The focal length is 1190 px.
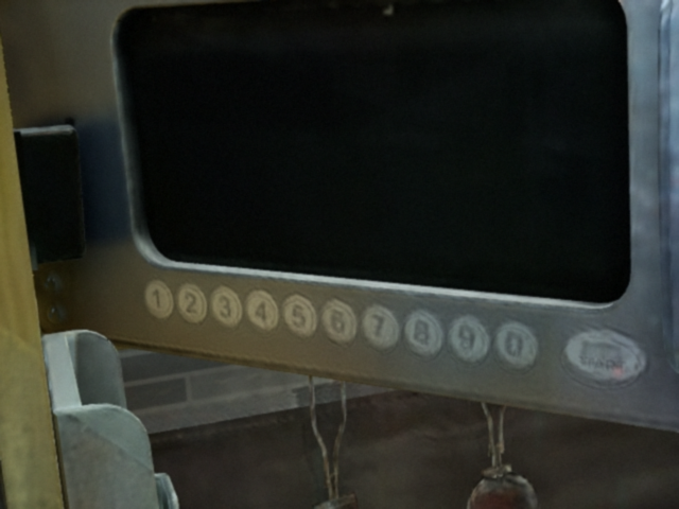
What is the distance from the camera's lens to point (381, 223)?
1.306 feet

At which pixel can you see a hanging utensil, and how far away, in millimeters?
(520, 491), 689 millimeters

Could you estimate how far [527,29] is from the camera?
13.90 inches

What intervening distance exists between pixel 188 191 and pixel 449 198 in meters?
0.110

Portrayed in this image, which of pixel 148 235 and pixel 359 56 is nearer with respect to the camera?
pixel 359 56

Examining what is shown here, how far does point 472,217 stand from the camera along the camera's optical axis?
37.8 centimetres

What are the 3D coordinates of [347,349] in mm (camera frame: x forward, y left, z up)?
(408, -3, -33)

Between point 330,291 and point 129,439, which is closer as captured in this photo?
point 129,439

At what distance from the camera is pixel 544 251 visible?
367 millimetres

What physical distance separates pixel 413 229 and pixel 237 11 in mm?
98

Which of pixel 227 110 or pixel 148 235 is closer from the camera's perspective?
pixel 227 110

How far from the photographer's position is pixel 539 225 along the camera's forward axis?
0.366 m

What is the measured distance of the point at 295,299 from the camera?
41.6cm

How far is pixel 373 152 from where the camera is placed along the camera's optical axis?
0.393 meters

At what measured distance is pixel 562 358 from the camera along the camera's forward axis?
36.3 cm

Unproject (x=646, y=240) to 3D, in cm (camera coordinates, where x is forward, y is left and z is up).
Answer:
(34.0, -8.8, 0.4)

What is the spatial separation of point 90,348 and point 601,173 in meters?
0.158

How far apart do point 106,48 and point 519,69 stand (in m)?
0.162
